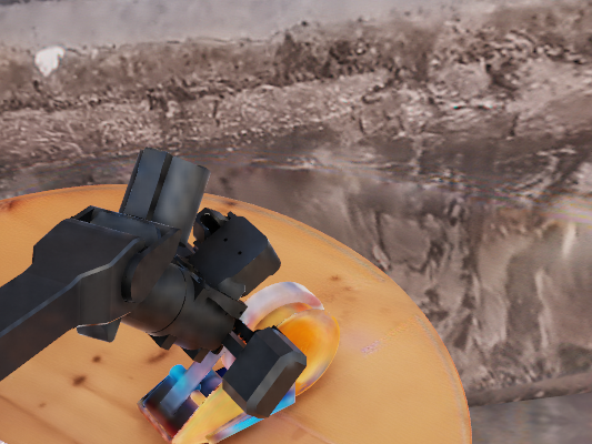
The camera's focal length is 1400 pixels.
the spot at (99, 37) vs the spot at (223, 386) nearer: The spot at (223, 386).
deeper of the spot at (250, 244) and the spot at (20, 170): The spot at (20, 170).
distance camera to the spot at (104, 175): 1.6 meters.
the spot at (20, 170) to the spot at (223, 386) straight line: 0.6 meters.
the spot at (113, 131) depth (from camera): 1.6 meters.
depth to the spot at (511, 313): 1.8 meters.
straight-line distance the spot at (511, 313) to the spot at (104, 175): 0.6 meters.
